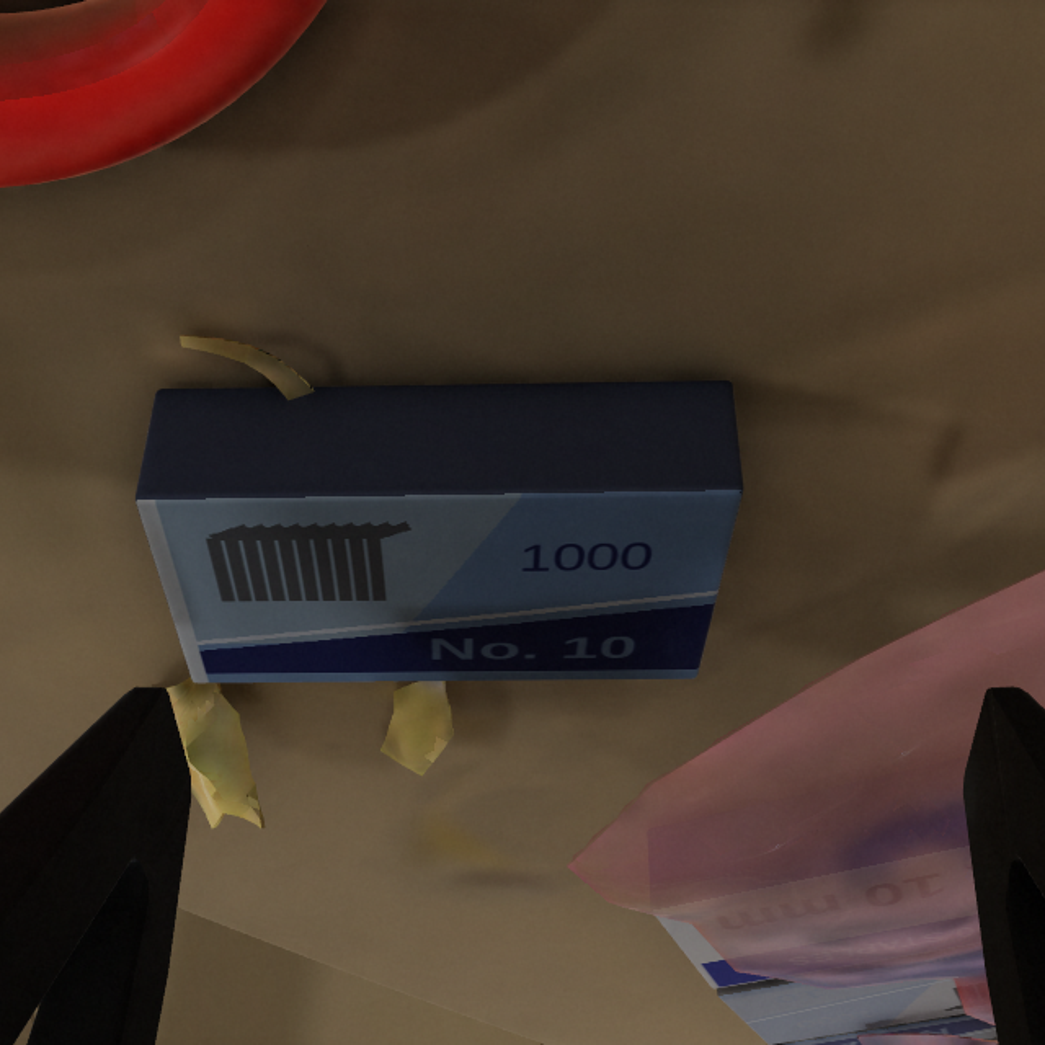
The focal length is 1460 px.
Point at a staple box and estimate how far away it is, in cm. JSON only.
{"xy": [565, 578], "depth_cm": 13.8}
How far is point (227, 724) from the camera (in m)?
0.17
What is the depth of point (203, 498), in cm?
12.6
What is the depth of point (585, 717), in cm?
19.0
